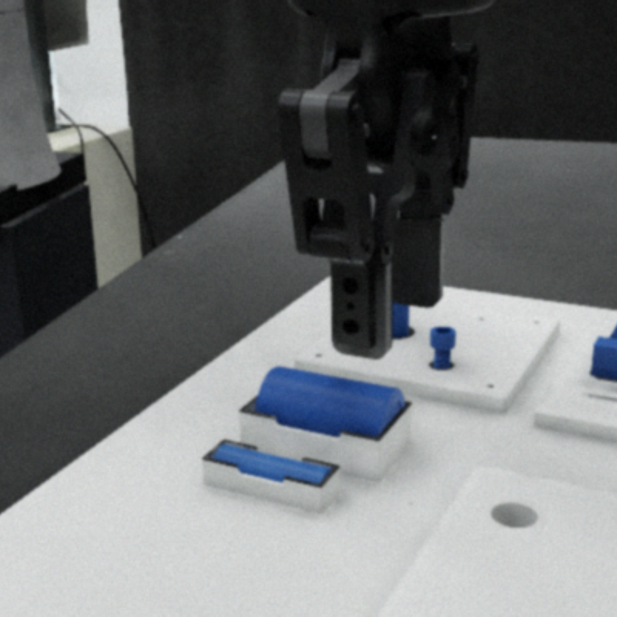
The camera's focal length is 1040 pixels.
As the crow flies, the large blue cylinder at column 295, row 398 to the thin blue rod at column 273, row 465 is 3.7 cm.
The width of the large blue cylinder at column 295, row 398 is 2.6 cm.
